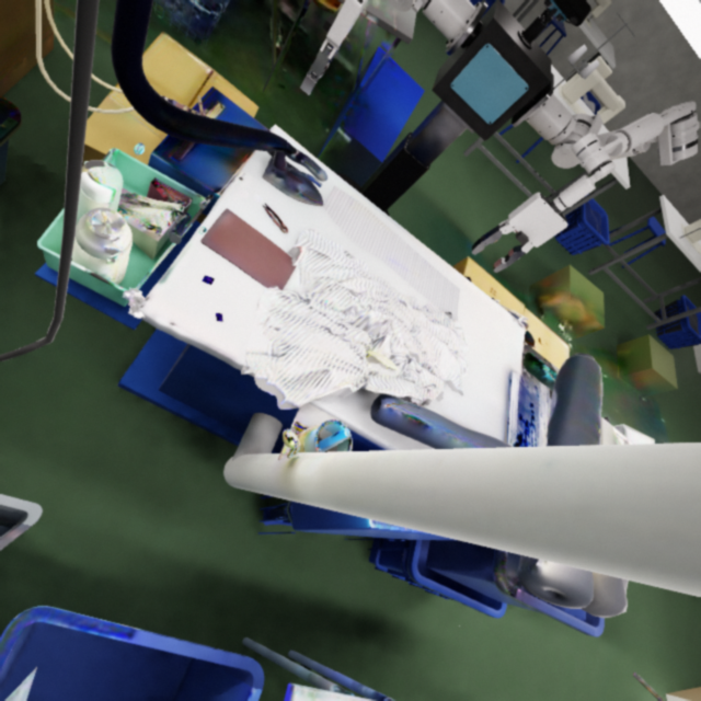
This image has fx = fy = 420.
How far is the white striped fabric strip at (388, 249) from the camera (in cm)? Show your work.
Actual span ≈ 61.4 cm
Opposite edges: (328, 197), (457, 307)
Span in the image = √((457 - 328)² + (307 - 197)²) = 170 px
Depth = focal length × actual span / span in the image = 420 × 61.4 / 170 = 151.7 cm
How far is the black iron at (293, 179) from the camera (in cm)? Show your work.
Actual span ≈ 13.4 cm
Opposite edges: (284, 193), (309, 157)
Span in the image = √((309 - 284)² + (193 - 157)²) = 44 px
Depth = focal length × actual span / span in the image = 420 × 13.4 / 44 = 127.9 cm
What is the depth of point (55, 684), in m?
1.239
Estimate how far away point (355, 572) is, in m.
1.862
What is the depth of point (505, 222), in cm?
147.4
